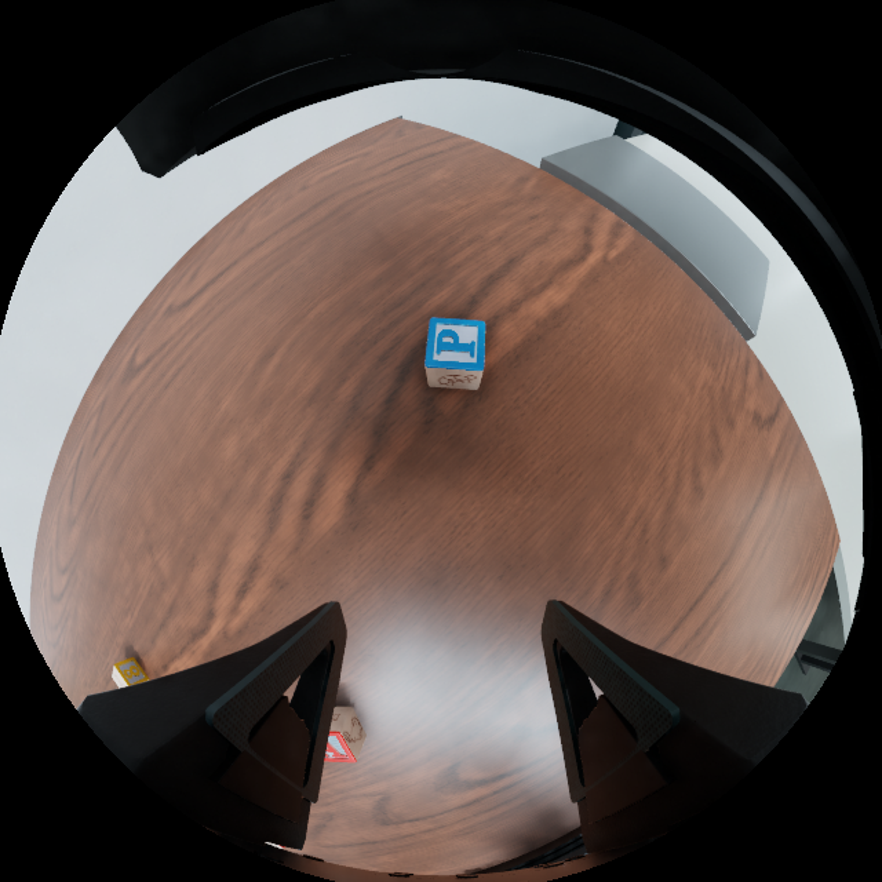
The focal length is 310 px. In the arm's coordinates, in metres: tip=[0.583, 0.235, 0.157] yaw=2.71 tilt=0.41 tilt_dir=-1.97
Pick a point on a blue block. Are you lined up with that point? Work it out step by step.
Blue block: pixel (451, 336)
Spot straight below the gripper: (446, 564)
Error right in the image ≈ 0.004 m
Error up in the image ≈ 0.121 m
Image right, in the arm's axes = (cos(yaw), sin(yaw)) = (cos(2.71), sin(2.71)) = (-0.908, 0.418)
Image up, in the arm's axes = (-sin(yaw), cos(yaw)) = (-0.418, -0.908)
Move = error right · image right + error up · image up = 0.004 · (-0.908, 0.418) + 0.121 · (-0.418, -0.908) = (-0.054, -0.108) m
New position = tip + move = (0.583, 0.235) + (-0.054, -0.108) = (0.529, 0.127) m
Length of the move = √((-0.054)² + (-0.108)²) = 0.121 m
Lined up (within 0.02 m)? 0.121 ≥ 0.02, so no
